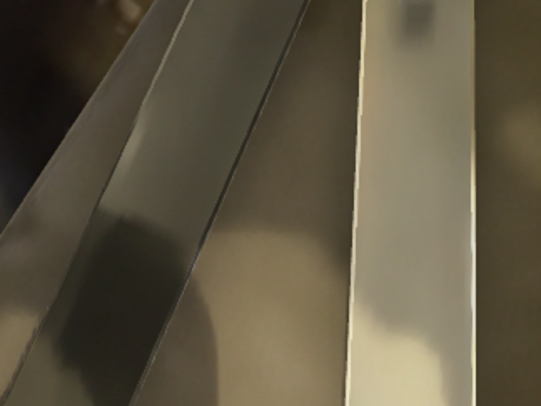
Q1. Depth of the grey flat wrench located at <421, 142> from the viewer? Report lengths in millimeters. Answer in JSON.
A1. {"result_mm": 170}

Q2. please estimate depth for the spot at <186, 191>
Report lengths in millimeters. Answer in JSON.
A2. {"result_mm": 174}

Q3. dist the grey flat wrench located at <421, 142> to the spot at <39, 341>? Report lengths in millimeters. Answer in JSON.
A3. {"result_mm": 62}

